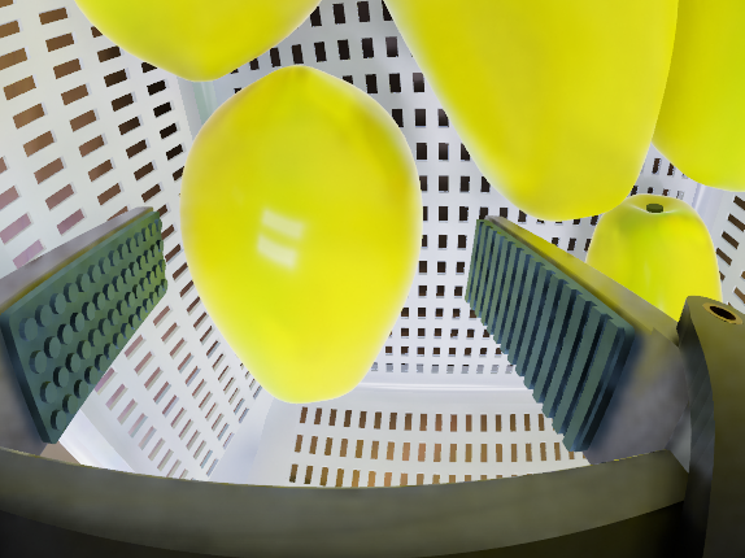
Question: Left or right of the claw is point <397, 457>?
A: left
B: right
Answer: B: right

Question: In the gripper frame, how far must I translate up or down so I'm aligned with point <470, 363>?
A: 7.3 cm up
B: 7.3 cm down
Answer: B: 7.3 cm down

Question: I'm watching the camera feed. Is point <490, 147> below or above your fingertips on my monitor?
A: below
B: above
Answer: B: above

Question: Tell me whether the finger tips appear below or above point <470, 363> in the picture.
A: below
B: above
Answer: B: above

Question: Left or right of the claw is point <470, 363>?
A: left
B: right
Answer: B: right

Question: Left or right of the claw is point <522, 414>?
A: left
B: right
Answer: B: right

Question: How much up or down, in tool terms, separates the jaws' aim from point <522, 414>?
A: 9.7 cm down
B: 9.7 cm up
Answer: A: 9.7 cm down

